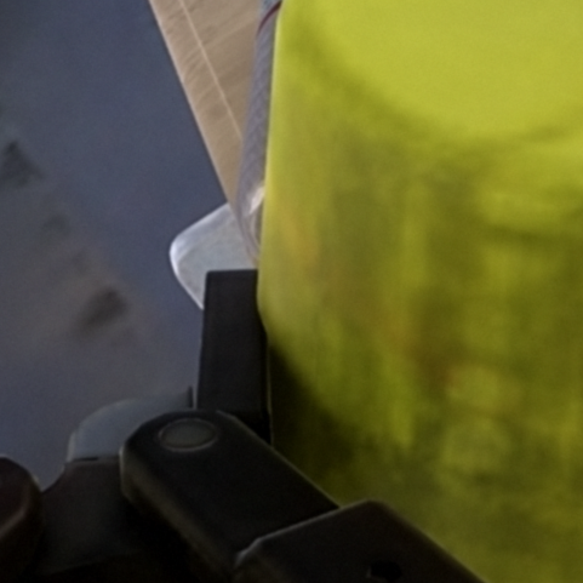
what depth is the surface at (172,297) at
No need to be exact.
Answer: 207 cm.
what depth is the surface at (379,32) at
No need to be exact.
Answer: 12 cm.
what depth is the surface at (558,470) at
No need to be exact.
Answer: 12 cm.
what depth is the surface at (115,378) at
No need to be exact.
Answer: 202 cm.
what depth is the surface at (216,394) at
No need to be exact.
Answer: 13 cm.
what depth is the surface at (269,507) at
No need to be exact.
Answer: 11 cm.
